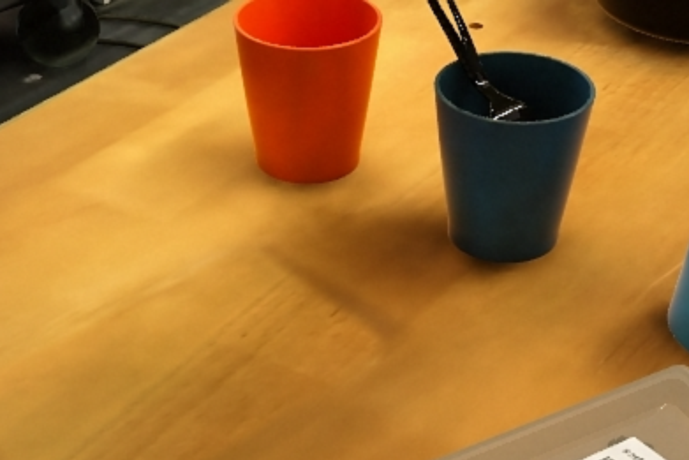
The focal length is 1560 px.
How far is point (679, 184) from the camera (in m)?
0.844
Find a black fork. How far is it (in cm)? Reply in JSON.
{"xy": [522, 113], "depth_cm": 76.3}
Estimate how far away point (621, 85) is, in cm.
93.9
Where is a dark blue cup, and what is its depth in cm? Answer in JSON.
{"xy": [487, 166], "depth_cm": 73.7}
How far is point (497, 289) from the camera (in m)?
0.758
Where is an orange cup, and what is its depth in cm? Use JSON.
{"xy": [309, 53], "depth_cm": 77.9}
